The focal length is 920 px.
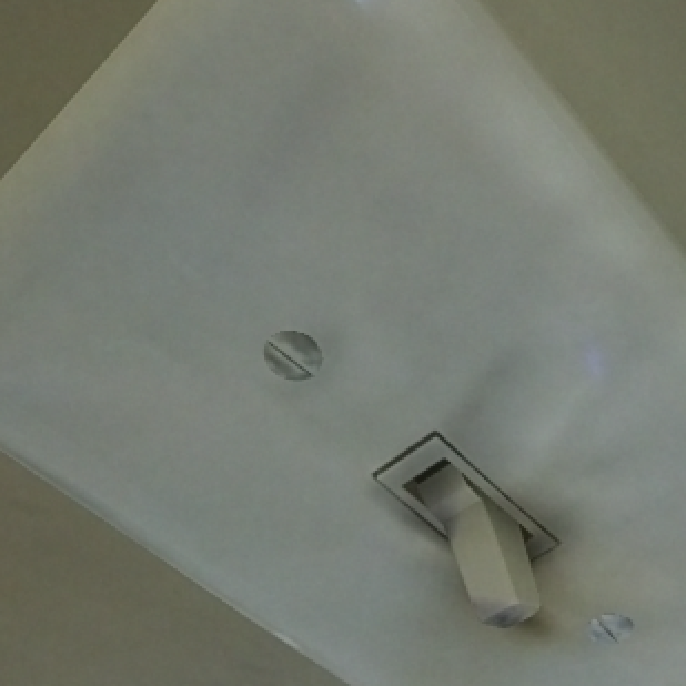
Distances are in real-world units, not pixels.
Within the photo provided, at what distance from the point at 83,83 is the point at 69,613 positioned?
8.3cm

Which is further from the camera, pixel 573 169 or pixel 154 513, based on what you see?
pixel 154 513

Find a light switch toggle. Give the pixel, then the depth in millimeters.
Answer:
(465, 509), 112 millimeters

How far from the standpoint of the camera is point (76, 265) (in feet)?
0.332

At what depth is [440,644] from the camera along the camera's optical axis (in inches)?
5.03

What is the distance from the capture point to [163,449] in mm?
114

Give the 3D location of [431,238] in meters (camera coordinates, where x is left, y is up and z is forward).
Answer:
(-0.009, 0.010, 0.094)

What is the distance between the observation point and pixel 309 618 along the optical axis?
127 mm

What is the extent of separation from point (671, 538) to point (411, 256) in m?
0.051

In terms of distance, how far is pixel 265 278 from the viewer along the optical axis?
100 millimetres

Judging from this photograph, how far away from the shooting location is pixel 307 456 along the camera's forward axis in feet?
0.370

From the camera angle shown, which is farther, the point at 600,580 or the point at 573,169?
the point at 600,580

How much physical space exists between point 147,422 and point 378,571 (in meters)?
0.035

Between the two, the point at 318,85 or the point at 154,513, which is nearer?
the point at 318,85

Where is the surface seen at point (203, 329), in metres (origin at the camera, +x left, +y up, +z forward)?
(0.015, 0.001, 0.105)

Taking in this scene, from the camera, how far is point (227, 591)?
0.414ft

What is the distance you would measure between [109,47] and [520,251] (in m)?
0.044

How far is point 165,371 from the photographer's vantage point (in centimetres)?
10.9
